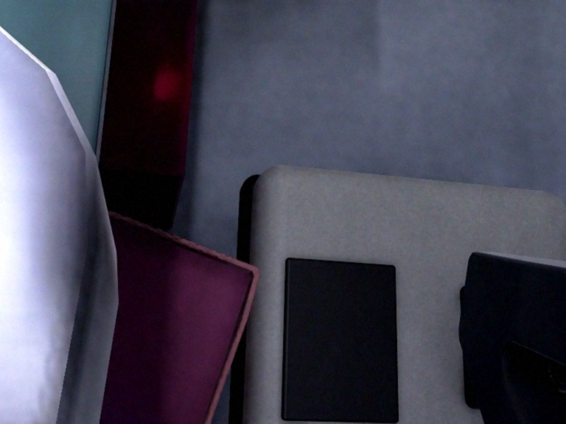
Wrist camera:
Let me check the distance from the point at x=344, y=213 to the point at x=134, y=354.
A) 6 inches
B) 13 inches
B)
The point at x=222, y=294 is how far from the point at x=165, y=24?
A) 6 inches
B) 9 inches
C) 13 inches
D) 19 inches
C)
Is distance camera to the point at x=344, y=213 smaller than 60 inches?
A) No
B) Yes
B)
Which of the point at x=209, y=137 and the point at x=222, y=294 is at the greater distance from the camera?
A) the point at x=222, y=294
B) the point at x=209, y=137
B)
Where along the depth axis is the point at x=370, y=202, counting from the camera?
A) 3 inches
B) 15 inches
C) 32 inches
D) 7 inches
C)
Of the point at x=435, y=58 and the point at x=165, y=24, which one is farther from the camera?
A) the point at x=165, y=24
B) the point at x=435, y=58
B)
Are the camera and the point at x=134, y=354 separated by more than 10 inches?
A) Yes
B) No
A)
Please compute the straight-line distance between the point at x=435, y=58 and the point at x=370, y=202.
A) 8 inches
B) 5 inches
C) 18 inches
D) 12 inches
C)
